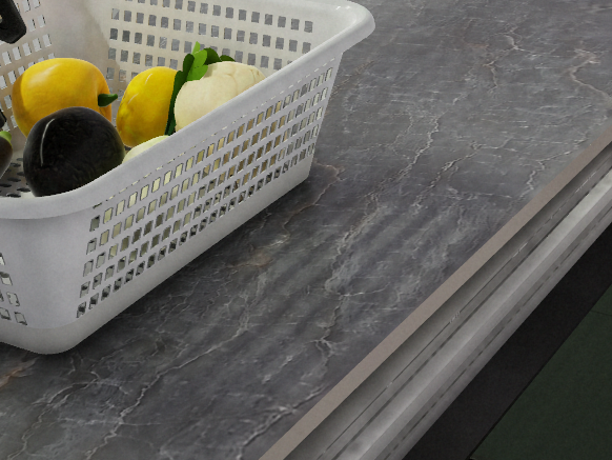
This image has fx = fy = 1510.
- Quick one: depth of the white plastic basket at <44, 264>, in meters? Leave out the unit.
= 0.751
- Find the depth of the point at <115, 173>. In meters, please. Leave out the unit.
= 0.737
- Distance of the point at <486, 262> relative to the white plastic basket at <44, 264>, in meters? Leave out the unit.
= 0.288
